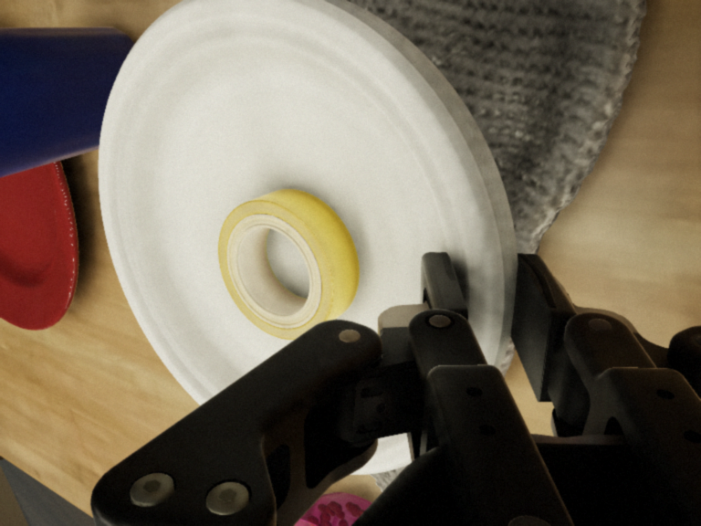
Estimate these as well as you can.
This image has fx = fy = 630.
Q: Guess how far the point at (229, 408) is from the lens. Give it in mm. Leave out the unit.
A: 96
Q: how far the point at (33, 320) from the point at (150, 313)
Give it in mm. Leave out the unit.
A: 348
Q: At what distance from the camera does the point at (61, 132) appear? Give it in mm. Leave out the unit.
A: 332
Q: Which is nearer in depth, the point at (33, 320) or the point at (205, 312)?
A: point at (205, 312)
Q: Let me check the distance from the point at (229, 408) to the point at (205, 312). Give it in mm. Leave out the unit.
A: 145
